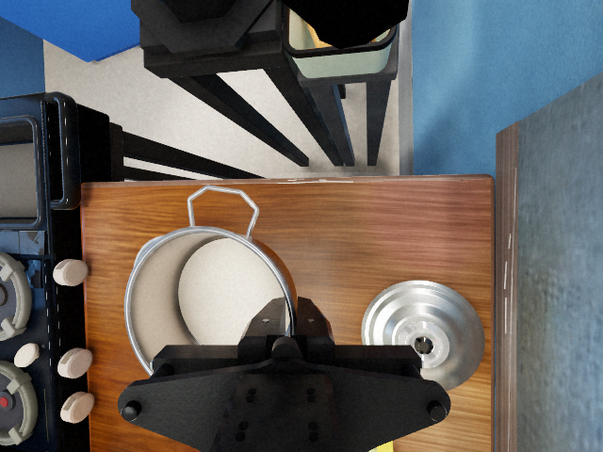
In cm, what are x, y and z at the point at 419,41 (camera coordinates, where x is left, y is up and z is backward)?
(-22.2, 34.6, -52.6)

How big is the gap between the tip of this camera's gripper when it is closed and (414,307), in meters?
0.11

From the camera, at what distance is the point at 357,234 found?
0.763ft

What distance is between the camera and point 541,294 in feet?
0.52

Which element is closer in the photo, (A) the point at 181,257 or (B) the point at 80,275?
(A) the point at 181,257

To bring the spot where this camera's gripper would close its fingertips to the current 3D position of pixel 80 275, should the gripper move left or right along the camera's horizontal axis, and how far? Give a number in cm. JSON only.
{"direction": "left", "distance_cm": 22.1}

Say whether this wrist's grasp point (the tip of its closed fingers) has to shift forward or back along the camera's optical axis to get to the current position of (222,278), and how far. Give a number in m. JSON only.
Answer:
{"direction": "forward", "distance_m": 0.025}

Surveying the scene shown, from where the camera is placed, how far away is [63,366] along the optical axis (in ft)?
0.91

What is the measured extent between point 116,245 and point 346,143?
470mm

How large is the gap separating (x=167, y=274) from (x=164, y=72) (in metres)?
0.24

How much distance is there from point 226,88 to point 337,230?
286 millimetres

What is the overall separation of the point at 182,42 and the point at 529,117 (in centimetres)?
28.0

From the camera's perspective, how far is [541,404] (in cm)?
15.9

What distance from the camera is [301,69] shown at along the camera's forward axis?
0.28 metres

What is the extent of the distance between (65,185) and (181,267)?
18.8 cm

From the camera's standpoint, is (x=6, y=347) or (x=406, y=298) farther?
(x=6, y=347)

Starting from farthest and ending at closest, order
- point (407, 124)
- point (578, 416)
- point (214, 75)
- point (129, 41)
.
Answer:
point (129, 41)
point (407, 124)
point (214, 75)
point (578, 416)

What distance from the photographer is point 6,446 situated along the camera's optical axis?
0.31m

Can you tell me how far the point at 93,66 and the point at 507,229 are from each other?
1495 mm

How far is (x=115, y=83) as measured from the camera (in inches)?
43.49

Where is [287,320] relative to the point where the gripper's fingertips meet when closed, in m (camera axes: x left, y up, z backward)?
(0.003, -0.007, -0.018)

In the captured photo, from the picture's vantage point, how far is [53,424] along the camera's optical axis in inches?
11.36

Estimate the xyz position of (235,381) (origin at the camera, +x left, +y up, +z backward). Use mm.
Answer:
(20, -48, -86)

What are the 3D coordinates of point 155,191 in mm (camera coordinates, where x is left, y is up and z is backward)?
(143, 34, -275)

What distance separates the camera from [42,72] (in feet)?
3.85

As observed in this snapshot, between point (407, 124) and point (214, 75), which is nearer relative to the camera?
point (214, 75)

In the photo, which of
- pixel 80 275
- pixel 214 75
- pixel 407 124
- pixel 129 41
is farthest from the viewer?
pixel 129 41
